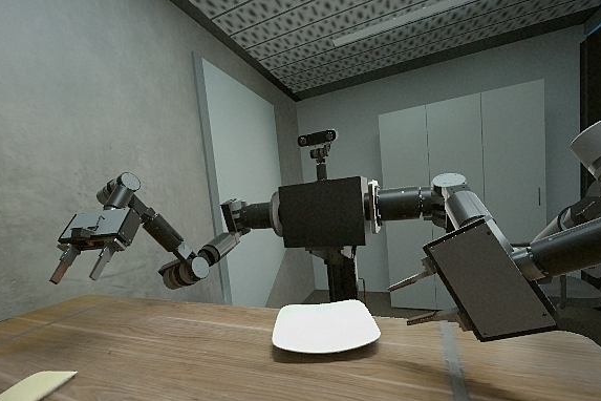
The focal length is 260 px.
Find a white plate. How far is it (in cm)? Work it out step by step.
Position in the image: (315, 329)
Edge pixels: (272, 331), (376, 323)
Span in the image = √((376 - 272)² + (331 - 323)²) = 104 px
Real span ≈ 21.4 cm
Distance from the camera = focal length × real span / span in the image = 260 × 21.4 / 104 = 53.5 cm
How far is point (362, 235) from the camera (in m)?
0.942
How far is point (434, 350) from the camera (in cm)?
45.5
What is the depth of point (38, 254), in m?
0.926
